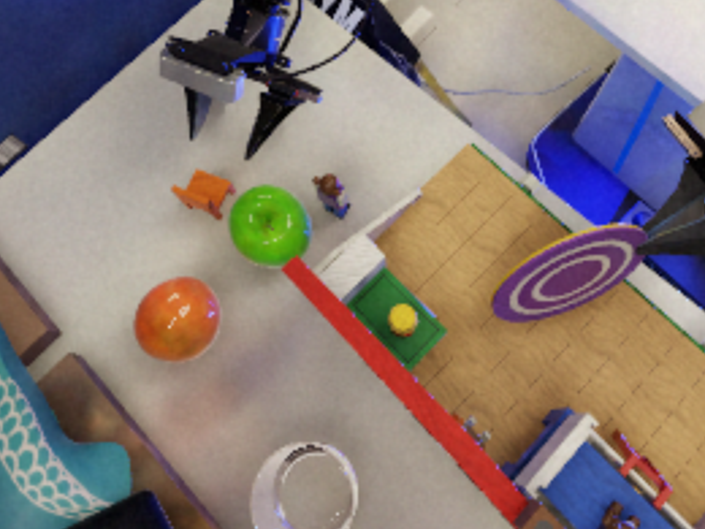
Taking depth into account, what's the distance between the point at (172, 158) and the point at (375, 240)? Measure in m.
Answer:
About 0.250 metres
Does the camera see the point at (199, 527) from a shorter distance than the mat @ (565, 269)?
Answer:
No
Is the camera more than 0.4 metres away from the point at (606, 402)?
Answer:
Yes
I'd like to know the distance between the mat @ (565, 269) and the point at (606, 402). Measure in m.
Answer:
About 0.132 metres
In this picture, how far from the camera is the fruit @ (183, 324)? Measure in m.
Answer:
About 0.607 metres
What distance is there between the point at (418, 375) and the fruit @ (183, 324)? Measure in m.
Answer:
About 0.206 metres
